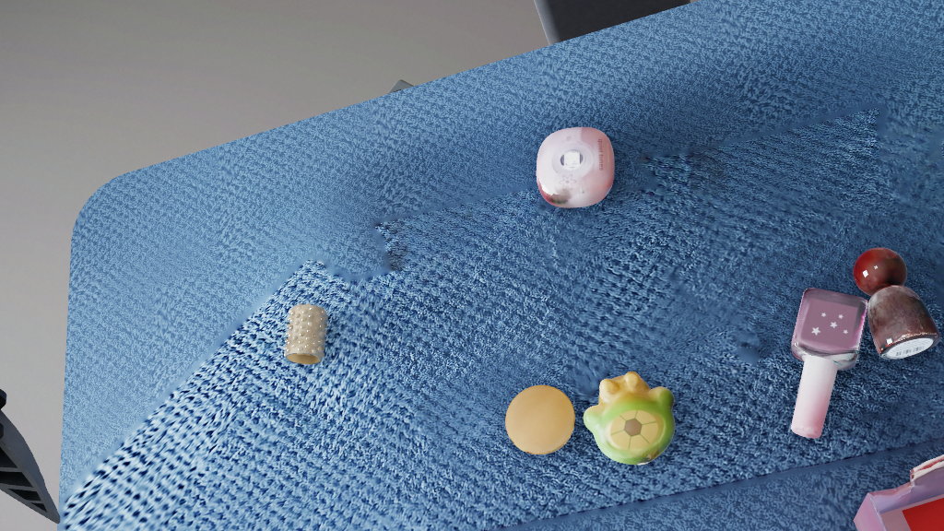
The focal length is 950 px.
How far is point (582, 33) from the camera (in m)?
0.77
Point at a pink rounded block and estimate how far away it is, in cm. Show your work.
Location: (562, 164)
Opposite edges: (536, 167), (614, 167)
Size in the image = 614 - 536 = 78 px
Physical size ≈ 4.9 cm
Depth = focal length × physical size / size in the image = 950 × 4.9 / 78 = 59.7 cm
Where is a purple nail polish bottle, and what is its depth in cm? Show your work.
Location: (837, 324)
Opposite edges: (805, 436), (837, 292)
Size in the image = √((837 - 805)² + (436 - 292)²) = 148 px
Physical size ≈ 8.1 cm
Depth = focal length × physical size / size in the image = 950 × 8.1 / 148 = 52.0 cm
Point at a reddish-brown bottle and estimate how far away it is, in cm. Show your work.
Location: (902, 319)
Opposite edges: (873, 248), (913, 355)
Size in the image = √((913 - 873)² + (355 - 248)²) = 114 px
Physical size ≈ 6.0 cm
Depth = focal length × physical size / size in the image = 950 × 6.0 / 114 = 50.0 cm
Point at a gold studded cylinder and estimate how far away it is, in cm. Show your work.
Location: (310, 324)
Opposite edges: (302, 364), (309, 304)
Size in the image = √((309 - 302)² + (364 - 304)²) = 60 px
Physical size ≈ 4.0 cm
Depth = focal length × physical size / size in the image = 950 × 4.0 / 60 = 63.3 cm
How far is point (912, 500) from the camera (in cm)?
46.9
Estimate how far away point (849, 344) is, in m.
0.50
